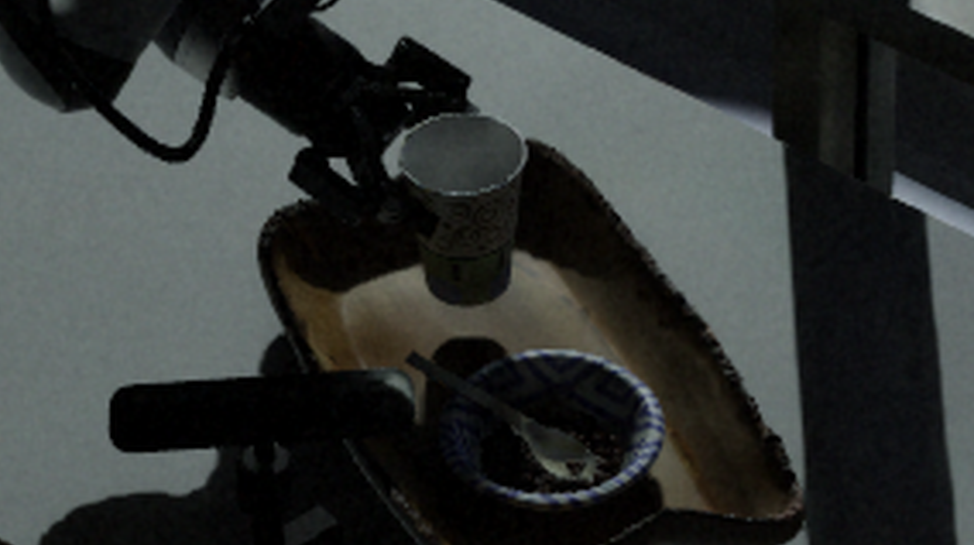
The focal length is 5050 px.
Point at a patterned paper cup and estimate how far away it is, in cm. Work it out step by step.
Location: (478, 245)
Opposite edges: (462, 113), (462, 307)
Size in the image = 307 − 113 = 194 px
Real size ≈ 13.3 cm
Depth = focal length × real size / size in the image = 5050 × 13.3 / 194 = 346.2 cm
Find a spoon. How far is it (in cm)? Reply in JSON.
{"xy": [557, 443], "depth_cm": 339.9}
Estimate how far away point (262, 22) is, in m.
3.368
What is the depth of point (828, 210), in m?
3.611
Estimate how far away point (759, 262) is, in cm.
357.2
